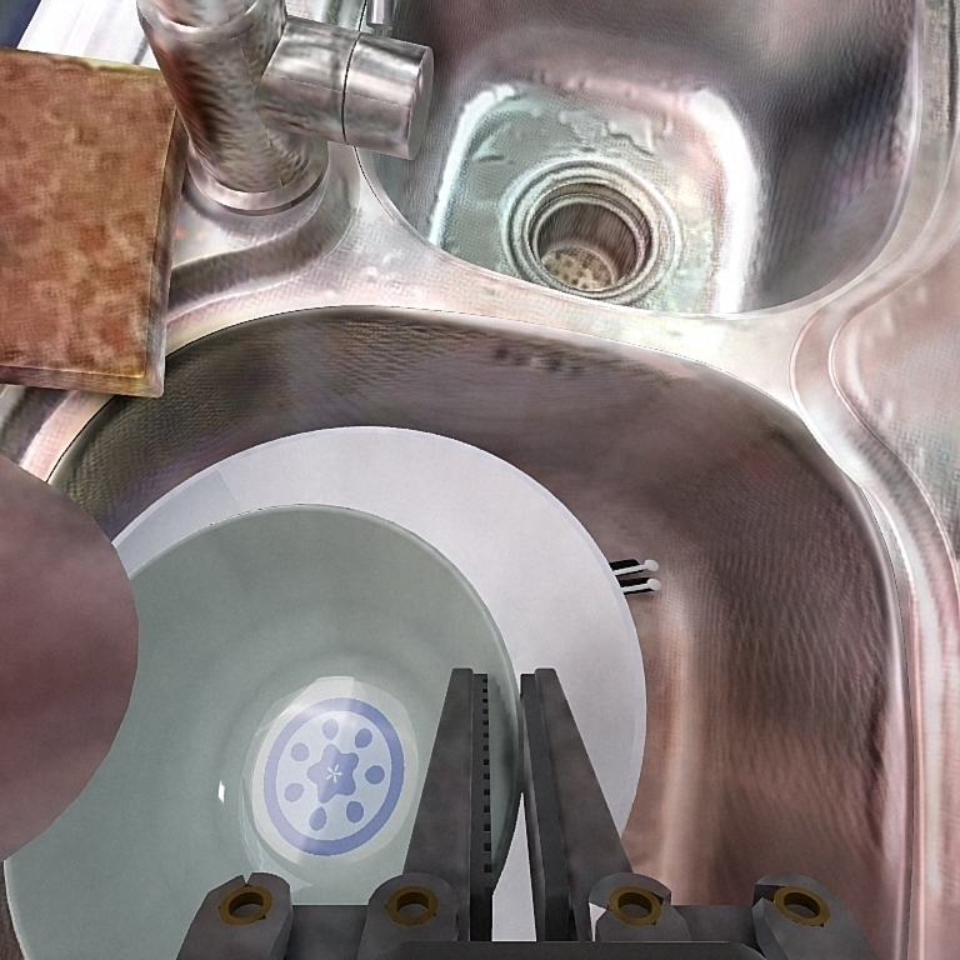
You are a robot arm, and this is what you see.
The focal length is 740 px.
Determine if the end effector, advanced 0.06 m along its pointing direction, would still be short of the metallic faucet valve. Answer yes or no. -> Yes.
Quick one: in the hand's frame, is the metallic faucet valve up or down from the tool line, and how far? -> 0.148 m up.
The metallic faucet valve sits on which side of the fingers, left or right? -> Left.
